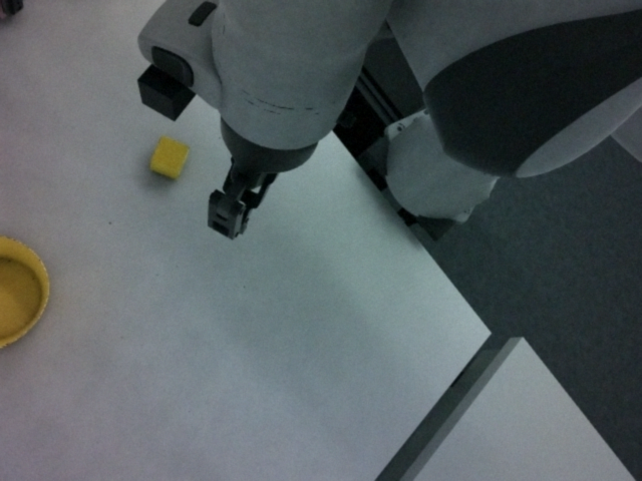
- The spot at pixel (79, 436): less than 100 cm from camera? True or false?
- true
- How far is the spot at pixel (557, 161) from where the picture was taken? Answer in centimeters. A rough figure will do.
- around 22 cm
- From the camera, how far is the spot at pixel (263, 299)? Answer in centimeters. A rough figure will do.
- around 61 cm
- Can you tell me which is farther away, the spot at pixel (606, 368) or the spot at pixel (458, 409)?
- the spot at pixel (606, 368)
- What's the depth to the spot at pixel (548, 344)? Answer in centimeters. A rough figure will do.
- around 174 cm
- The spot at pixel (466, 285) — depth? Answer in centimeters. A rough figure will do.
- around 167 cm
